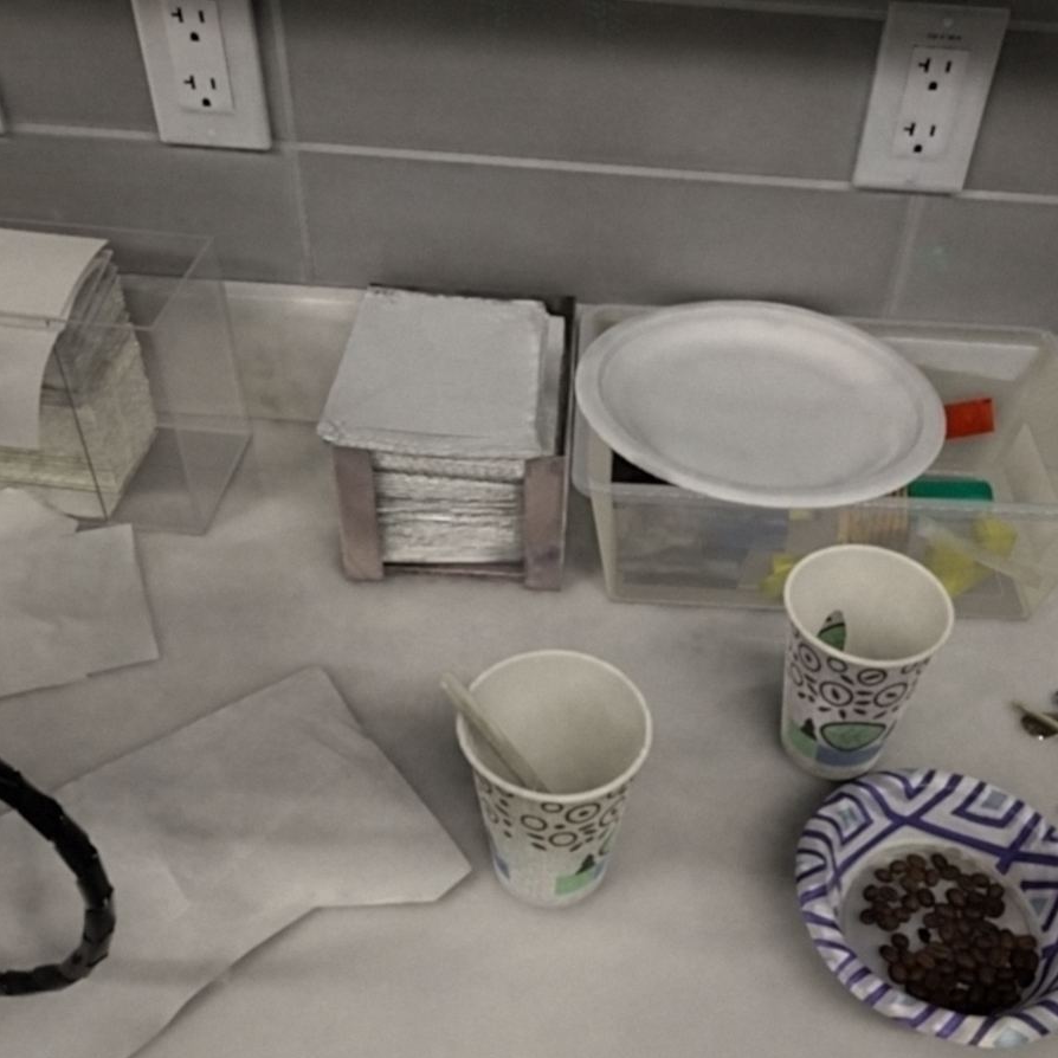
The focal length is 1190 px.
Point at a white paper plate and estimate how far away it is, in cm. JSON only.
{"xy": [820, 405], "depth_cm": 76.1}
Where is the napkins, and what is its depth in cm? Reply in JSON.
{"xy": [458, 402], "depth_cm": 70.0}
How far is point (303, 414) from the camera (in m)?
0.874
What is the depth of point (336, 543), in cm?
78.8
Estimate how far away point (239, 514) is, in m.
0.802
